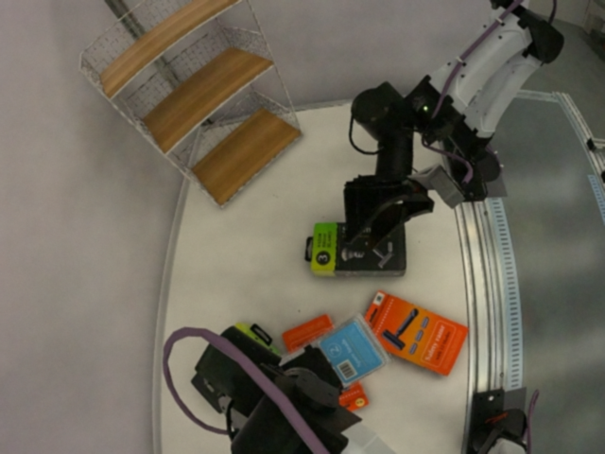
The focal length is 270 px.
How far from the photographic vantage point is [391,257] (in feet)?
1.589

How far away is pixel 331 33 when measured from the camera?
0.579 meters

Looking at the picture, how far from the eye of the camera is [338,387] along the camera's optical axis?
1.031 feet

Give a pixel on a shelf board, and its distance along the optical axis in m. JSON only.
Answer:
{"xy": [164, 39], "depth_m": 0.345}

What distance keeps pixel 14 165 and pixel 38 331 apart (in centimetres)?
29.8

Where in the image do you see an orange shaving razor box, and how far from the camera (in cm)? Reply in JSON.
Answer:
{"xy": [429, 341], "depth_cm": 43.5}

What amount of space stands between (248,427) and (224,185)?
628 millimetres

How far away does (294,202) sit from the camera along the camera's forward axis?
0.644 meters

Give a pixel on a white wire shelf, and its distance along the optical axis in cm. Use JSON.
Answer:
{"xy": [139, 130], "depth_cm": 40.4}

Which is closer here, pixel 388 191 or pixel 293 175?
pixel 388 191

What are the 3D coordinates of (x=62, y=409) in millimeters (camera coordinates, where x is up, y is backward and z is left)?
(-357, -297, 470)

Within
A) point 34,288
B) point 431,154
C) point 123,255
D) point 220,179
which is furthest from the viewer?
point 220,179

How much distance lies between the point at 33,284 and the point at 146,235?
338 millimetres

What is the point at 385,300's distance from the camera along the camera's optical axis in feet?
1.622

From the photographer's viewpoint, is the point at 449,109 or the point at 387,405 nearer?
the point at 449,109

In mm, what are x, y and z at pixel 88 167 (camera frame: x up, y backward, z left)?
(127, -449, 460)

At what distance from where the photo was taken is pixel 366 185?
0.360 m

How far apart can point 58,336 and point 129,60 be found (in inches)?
21.04

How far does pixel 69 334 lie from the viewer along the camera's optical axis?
1.209 feet

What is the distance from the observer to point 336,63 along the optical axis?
0.672m
